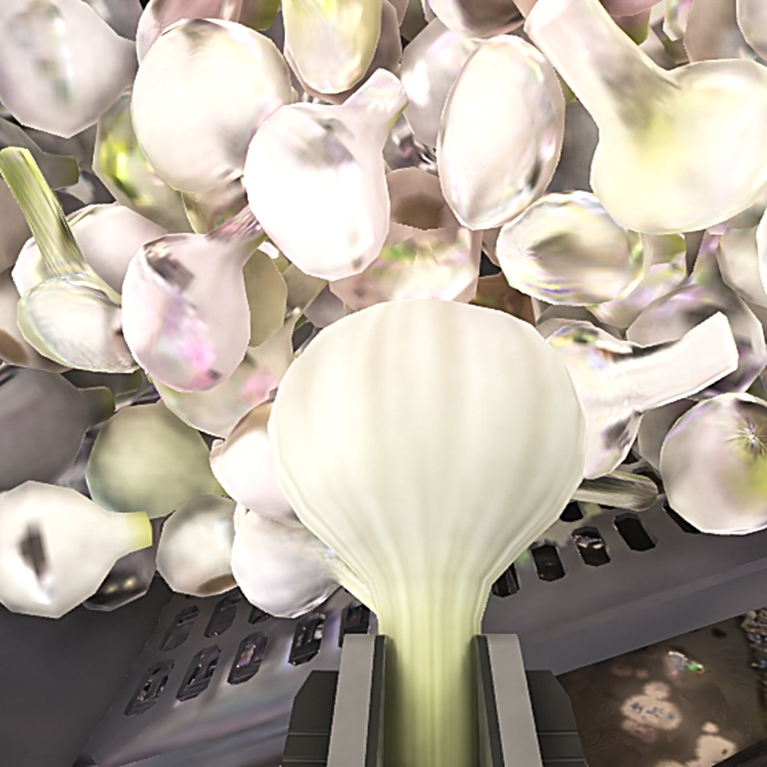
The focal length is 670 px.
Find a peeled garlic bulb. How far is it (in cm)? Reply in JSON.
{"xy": [429, 513], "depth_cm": 10.4}
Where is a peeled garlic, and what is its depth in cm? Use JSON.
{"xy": [597, 253], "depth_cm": 18.4}
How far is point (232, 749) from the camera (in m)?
0.190
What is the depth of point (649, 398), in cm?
18.4
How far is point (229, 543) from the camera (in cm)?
25.3
